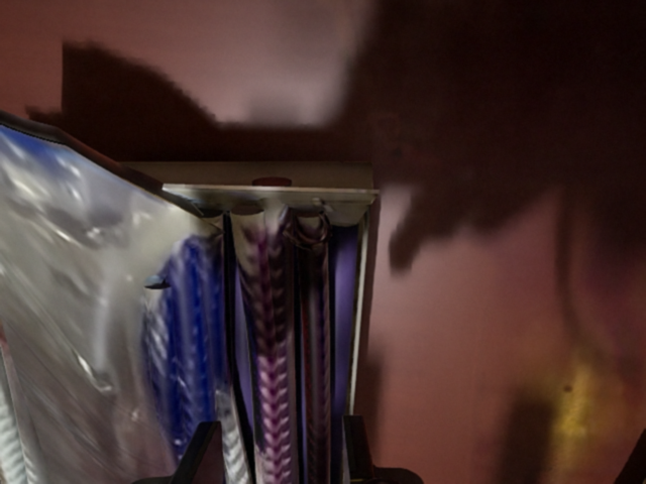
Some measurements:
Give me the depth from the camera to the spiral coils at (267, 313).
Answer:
187 mm
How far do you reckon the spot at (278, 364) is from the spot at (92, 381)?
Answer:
77 mm
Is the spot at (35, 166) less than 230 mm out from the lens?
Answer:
yes
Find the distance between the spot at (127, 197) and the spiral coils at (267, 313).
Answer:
69 mm
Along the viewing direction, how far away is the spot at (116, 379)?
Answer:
194 mm
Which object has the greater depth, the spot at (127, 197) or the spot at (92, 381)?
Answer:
the spot at (92, 381)
